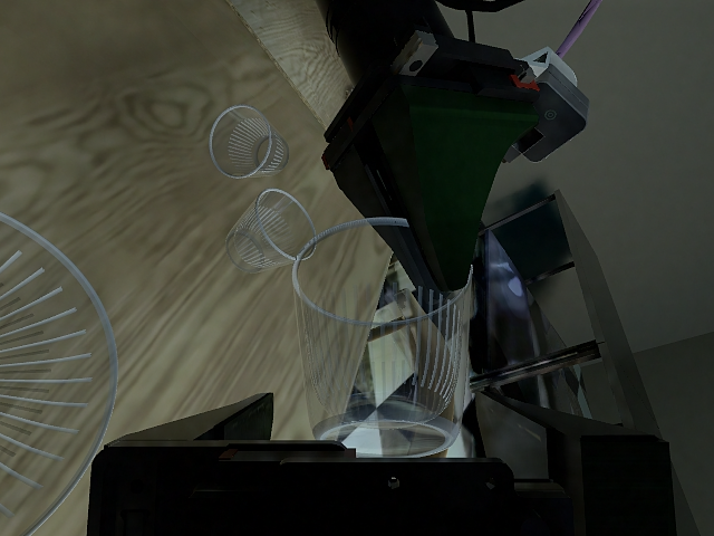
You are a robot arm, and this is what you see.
What is the depth value of the clear glass near (368, 316)? No need to be exact.
Answer: Approx. 16 cm.
Please report the distance between the lens and the point at (145, 493). No need to be exact.
Answer: Approx. 10 cm.
Along the viewing direction, how far away is the point at (598, 465)? No need to be exact.
Answer: Approx. 11 cm.
